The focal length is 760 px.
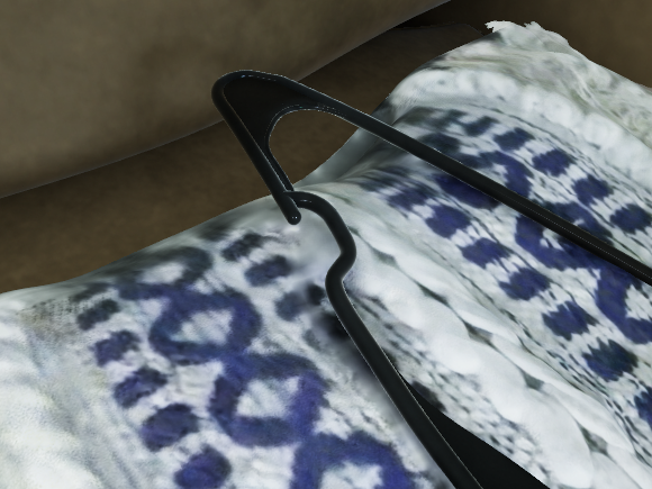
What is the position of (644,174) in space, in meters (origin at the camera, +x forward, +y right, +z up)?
(0.347, 0.141, 0.031)

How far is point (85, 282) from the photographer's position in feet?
1.036

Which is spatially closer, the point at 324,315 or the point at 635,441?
the point at 635,441

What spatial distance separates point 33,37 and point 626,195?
318mm

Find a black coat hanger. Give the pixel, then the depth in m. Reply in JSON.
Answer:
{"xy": [248, 107], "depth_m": 0.350}

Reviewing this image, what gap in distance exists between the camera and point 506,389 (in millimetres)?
249

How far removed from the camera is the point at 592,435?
0.241 m

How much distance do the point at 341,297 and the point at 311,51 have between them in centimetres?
29.8

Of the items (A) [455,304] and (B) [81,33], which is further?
(B) [81,33]

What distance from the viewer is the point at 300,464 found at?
234mm

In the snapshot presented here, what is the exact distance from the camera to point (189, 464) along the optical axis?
237mm

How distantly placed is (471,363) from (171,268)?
0.128 meters

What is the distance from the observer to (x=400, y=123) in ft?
1.348

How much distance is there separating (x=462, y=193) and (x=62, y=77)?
245 mm

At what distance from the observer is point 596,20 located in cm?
65.7

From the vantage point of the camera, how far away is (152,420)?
0.817ft

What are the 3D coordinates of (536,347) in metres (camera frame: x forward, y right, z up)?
(0.271, 0.074, -0.037)

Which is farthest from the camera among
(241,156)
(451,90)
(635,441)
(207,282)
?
(241,156)
